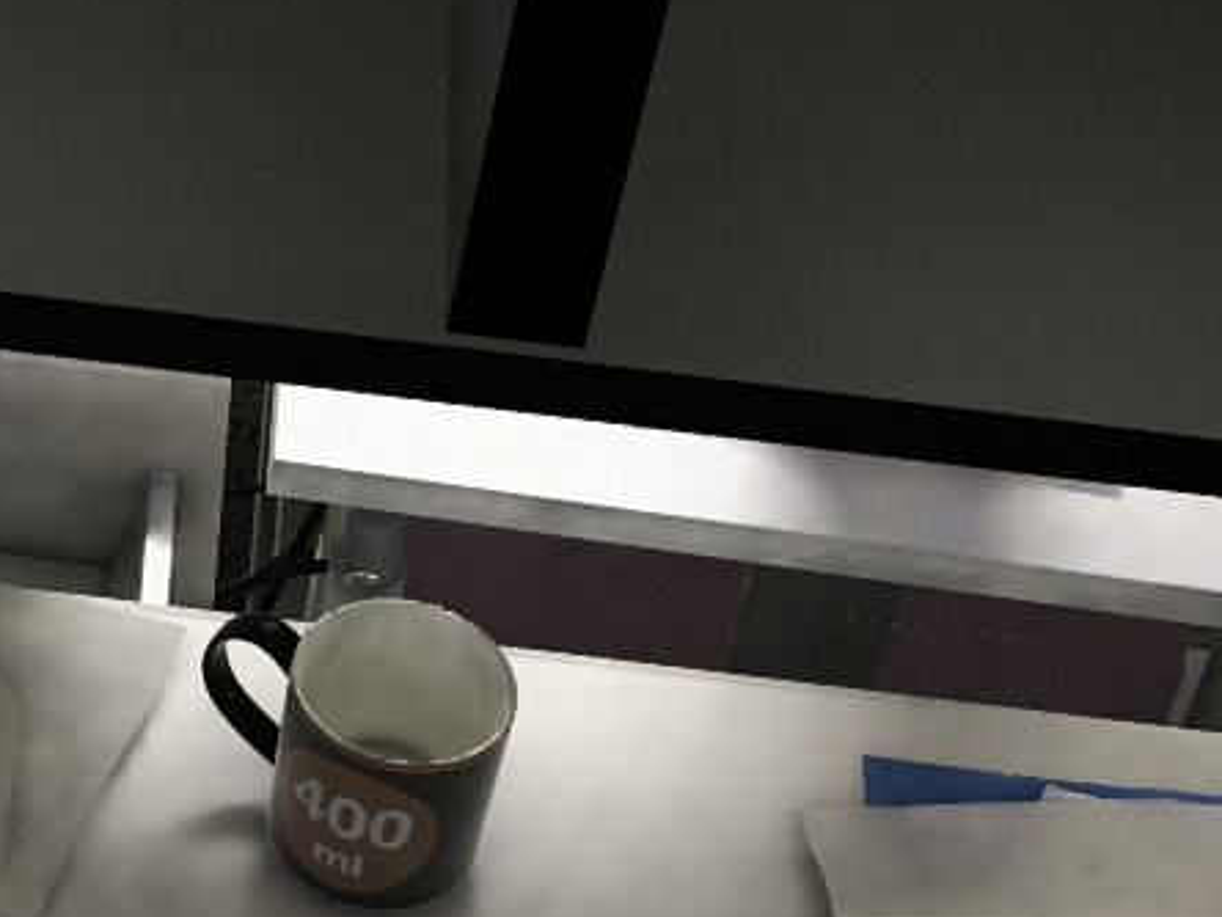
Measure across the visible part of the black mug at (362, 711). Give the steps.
True size ≈ 12.3 cm
Endpoints: (351, 603), (383, 911)
Size in the image = sqrt((383 - 351)^2 + (911 - 603)^2) = 310 px
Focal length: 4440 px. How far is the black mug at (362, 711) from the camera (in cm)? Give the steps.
Depth = focal length * true size / size in the image = 4440 * 12.3 / 310 = 176.2 cm
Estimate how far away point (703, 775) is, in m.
1.857
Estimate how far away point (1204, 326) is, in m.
1.047
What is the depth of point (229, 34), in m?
1.087
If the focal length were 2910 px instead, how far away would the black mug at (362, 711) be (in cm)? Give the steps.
Depth = focal length * true size / size in the image = 2910 * 12.3 / 310 = 115.5 cm
